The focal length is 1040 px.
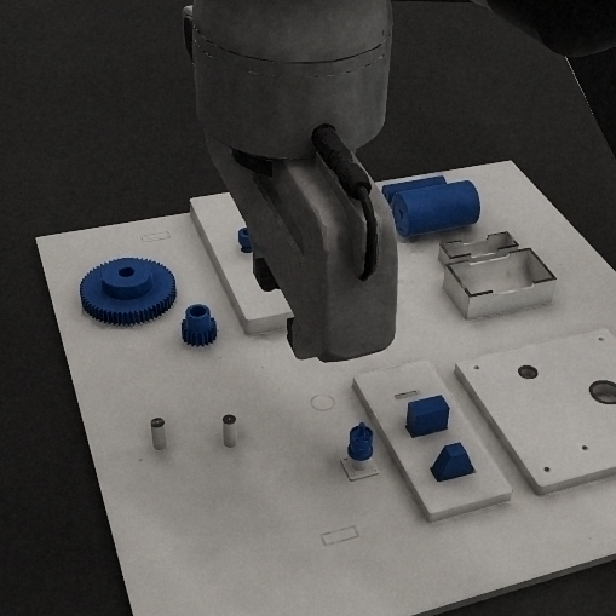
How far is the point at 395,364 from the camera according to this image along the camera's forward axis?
2.149 ft

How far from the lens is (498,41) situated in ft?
3.466

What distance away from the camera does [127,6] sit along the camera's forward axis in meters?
1.099

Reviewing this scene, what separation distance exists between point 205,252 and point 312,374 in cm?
15.0

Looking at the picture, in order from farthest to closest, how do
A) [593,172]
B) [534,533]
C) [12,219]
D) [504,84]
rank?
[504,84]
[593,172]
[12,219]
[534,533]

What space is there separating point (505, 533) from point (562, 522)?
33 millimetres

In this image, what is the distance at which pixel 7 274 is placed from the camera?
73.3 cm

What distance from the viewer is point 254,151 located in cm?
45.9

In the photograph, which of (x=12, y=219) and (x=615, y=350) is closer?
(x=615, y=350)

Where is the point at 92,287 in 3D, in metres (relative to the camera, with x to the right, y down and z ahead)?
(-0.142, -0.013, 0.696)

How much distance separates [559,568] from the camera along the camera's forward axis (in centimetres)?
53.1

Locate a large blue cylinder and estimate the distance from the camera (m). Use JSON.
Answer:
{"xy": [419, 217], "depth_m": 0.747}

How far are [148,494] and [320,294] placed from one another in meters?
0.190

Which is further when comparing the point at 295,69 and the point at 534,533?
the point at 534,533

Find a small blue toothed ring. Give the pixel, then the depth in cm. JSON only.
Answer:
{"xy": [191, 332], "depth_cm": 66.1}

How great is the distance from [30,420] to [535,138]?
0.505 meters

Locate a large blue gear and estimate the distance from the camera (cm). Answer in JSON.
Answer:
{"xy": [107, 293], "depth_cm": 68.9}

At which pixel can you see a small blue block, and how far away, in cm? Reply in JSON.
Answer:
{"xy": [448, 458], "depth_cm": 55.9}

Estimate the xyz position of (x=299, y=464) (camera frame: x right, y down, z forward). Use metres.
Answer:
(-0.005, 0.089, 0.587)

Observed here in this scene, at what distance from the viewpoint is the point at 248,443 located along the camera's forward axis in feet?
1.966

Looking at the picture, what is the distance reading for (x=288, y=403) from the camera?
0.626m
